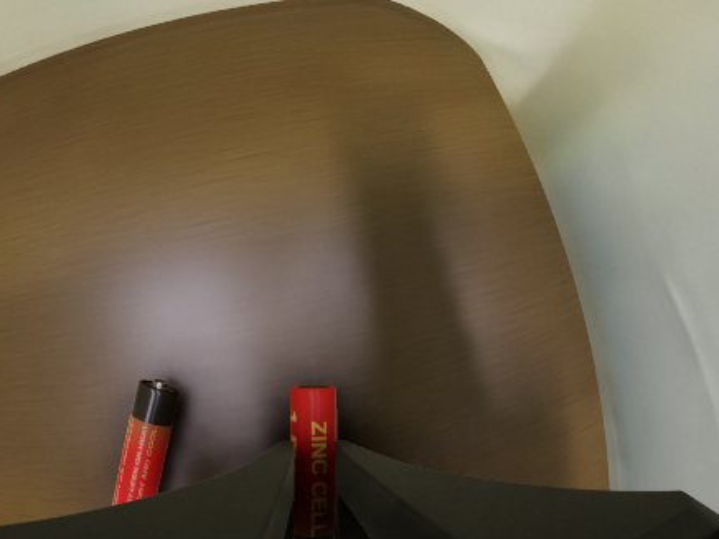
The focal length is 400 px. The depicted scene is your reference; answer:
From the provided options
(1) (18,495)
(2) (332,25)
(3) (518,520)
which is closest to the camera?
(3) (518,520)

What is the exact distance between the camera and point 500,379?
102 millimetres

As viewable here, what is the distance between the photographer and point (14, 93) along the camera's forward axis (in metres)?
0.09

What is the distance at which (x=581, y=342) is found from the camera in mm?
109

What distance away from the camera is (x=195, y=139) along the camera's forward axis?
3.99 inches

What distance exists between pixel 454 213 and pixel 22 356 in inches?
5.05

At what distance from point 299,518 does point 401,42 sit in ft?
0.47

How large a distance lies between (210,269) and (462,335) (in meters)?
0.07

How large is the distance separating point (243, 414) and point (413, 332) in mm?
47

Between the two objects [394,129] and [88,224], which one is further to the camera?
[394,129]

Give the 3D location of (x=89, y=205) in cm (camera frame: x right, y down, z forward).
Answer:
(-7.4, -1.7, 9.2)

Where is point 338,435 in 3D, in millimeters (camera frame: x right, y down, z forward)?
(-4, 41, 92)

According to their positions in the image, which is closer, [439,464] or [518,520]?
[518,520]

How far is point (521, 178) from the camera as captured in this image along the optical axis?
0.12m

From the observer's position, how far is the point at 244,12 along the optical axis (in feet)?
0.38

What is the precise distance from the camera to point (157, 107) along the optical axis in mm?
101

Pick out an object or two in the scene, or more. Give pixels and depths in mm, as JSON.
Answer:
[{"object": "red battery", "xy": [150, 396], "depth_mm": 76}]

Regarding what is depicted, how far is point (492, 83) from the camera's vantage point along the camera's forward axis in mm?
124
